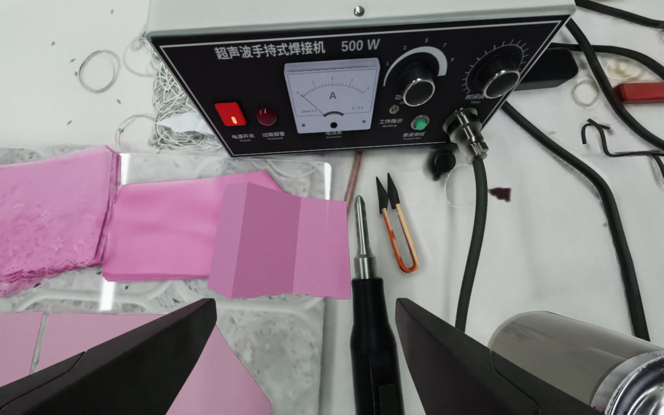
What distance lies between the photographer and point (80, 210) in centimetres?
21.9

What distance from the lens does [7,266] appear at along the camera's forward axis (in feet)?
0.692

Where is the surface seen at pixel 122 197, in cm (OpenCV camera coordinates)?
(-21.2, -1.0, 22.1)

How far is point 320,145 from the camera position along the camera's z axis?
0.725 ft

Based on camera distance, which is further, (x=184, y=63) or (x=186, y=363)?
(x=184, y=63)

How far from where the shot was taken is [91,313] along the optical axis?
0.209 meters

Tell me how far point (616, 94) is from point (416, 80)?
28.6 cm

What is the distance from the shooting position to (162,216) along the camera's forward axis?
21.8 cm

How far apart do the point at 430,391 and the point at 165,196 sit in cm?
26.0

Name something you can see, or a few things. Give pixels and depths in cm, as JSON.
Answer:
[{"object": "black cable", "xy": [460, 313], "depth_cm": 17.8}]

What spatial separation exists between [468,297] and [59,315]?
373 mm

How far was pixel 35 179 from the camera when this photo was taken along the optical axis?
0.226 meters

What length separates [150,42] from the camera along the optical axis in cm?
13.3

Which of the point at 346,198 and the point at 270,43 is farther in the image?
the point at 346,198

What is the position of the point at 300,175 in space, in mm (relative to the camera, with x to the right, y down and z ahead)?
(-33, -34, 231)

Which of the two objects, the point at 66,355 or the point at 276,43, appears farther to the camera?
the point at 66,355

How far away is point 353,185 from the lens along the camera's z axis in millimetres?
234

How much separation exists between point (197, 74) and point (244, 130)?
0.054 meters
